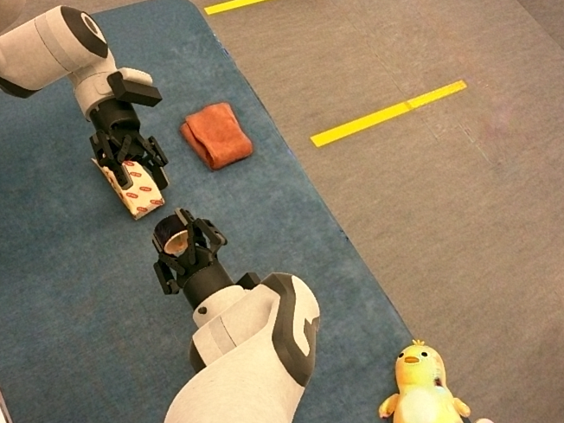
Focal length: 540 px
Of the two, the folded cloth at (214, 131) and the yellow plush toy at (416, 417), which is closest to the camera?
the yellow plush toy
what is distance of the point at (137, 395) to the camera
96.7 cm
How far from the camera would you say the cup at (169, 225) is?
88.6 cm
